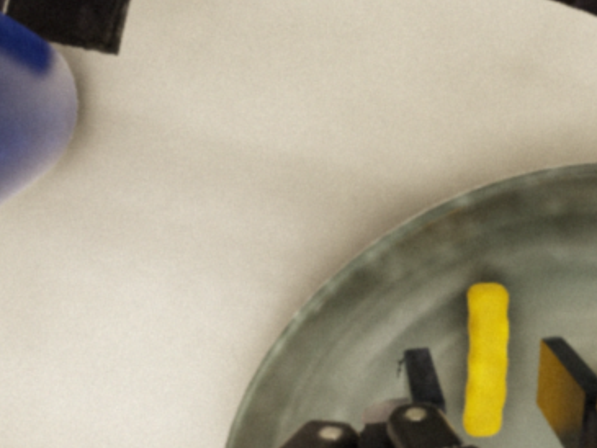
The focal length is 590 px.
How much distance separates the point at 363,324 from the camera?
0.618 ft

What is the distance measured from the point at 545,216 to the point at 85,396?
18.0 centimetres

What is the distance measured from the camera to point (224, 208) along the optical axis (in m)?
0.196

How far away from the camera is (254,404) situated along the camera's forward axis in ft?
0.565

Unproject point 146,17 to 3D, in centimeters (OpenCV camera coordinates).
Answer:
(-5.2, -6.9, 18.7)

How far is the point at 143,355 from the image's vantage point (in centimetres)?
21.0

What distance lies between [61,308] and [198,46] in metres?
0.107

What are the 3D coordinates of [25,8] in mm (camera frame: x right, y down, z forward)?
(-100, -77, 190)

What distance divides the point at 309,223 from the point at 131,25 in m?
0.090

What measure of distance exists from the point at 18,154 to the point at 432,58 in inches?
4.95

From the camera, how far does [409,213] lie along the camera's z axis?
190 mm

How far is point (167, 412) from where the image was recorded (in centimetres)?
21.3

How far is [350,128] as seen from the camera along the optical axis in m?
0.187

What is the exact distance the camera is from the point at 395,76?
0.182 meters
